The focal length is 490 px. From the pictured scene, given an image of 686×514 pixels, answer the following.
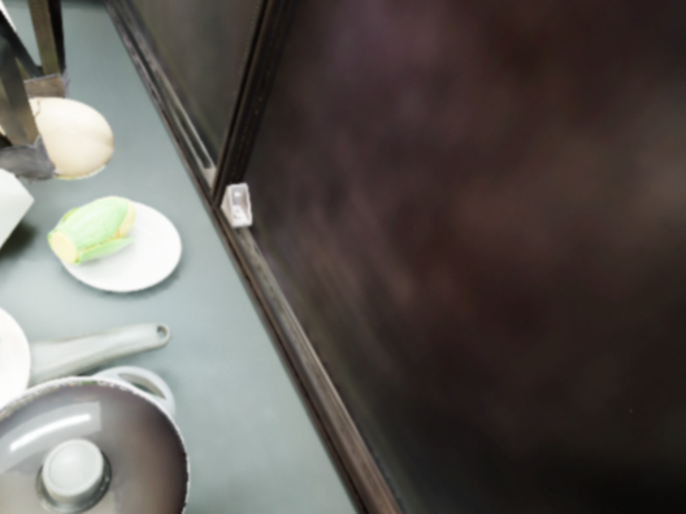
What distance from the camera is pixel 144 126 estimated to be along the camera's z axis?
51.9 cm

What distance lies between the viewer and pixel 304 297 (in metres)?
0.402

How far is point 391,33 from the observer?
0.913 feet

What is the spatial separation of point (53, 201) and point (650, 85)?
16.78 inches

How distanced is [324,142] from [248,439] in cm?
21.9

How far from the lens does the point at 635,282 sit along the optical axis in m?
0.203

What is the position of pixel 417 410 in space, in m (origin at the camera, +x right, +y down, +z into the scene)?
(0.046, 0.097, 0.316)

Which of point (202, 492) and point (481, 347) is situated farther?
point (202, 492)

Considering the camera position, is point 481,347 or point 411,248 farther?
point 411,248

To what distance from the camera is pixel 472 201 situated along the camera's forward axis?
256 millimetres

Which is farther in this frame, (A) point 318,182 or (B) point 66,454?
(A) point 318,182

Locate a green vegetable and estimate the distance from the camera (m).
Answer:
(69, 251), 0.354 m

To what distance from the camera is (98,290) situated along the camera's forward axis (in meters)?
0.377

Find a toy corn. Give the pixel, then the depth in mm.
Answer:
[100, 217], 365 mm

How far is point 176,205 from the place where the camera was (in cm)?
46.4

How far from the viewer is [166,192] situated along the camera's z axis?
47.0cm

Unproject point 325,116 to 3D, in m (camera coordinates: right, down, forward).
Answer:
(-0.013, -0.095, 0.338)

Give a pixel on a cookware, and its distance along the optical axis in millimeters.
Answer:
(127, 375), 298 millimeters

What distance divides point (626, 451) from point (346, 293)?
0.187 meters

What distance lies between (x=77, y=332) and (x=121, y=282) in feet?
0.172
